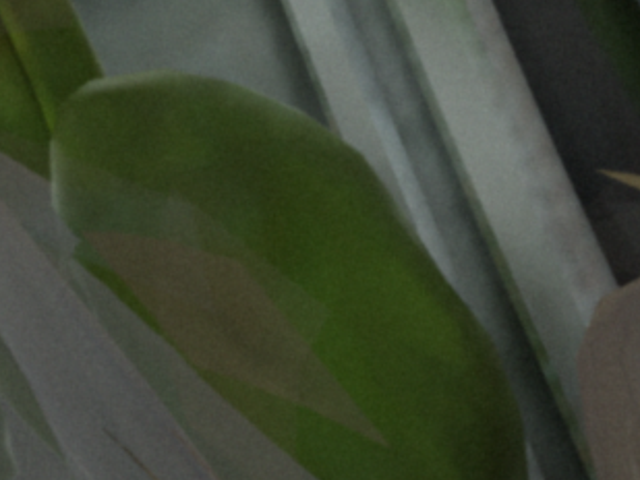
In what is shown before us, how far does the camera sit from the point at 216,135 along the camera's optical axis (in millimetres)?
296

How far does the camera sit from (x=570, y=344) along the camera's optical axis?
318mm

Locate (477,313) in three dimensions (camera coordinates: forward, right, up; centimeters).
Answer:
(34.1, 3.4, -1.6)

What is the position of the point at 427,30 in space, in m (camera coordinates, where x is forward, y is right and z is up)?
(0.345, 0.023, 0.046)

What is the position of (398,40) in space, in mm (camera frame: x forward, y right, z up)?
(362, 18, 46)

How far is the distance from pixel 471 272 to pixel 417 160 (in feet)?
0.10

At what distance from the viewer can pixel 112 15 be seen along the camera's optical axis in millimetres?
416

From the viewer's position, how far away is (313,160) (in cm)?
30.1

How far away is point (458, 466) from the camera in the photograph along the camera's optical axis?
0.922 feet

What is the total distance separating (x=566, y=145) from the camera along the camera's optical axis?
376 mm

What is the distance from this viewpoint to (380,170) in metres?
0.35

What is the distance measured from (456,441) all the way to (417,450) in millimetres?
12

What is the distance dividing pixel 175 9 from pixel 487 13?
8.7 cm

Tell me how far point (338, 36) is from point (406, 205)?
0.144 ft

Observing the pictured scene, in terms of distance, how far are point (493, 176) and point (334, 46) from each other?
0.05m

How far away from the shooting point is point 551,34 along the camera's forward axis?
0.38m

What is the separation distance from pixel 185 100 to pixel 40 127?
0.05m

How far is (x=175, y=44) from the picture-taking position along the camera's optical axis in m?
0.41
